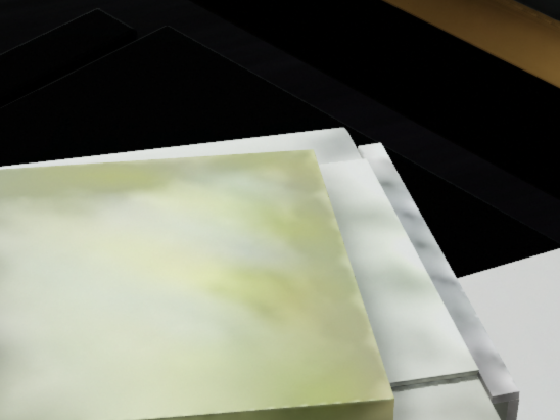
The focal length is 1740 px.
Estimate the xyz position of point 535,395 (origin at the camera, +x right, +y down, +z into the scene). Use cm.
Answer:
(7.8, 5.7, 53.1)

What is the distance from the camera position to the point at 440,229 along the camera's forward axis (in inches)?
57.85

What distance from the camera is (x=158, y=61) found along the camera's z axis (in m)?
1.67

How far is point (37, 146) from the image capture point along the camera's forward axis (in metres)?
1.55

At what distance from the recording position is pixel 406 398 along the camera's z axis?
0.33 metres

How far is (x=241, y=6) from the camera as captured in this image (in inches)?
46.09

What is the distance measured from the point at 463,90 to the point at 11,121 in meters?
0.64

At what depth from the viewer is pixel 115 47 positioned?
75.05 inches

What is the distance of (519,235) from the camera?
1.47m

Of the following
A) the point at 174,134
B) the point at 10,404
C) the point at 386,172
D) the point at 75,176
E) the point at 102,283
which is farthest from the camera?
the point at 174,134

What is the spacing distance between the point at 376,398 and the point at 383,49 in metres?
0.79

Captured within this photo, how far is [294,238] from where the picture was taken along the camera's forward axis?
0.35 metres

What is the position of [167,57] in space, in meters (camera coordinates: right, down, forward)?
(-0.109, -0.147, 1.672)

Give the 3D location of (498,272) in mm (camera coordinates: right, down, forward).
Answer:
(73, 21, 579)

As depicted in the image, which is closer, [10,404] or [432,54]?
[10,404]

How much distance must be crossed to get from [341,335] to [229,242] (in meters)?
0.04

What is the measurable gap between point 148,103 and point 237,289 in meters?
1.29

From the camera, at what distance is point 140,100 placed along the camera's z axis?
161.3 centimetres

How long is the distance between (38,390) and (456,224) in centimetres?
118.4

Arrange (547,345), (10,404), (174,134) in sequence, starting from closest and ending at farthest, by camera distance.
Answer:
(10,404) < (547,345) < (174,134)

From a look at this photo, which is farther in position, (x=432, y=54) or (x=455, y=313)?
(x=432, y=54)

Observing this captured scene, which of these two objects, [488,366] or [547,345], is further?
[547,345]

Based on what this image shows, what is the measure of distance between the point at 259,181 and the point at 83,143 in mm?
1209
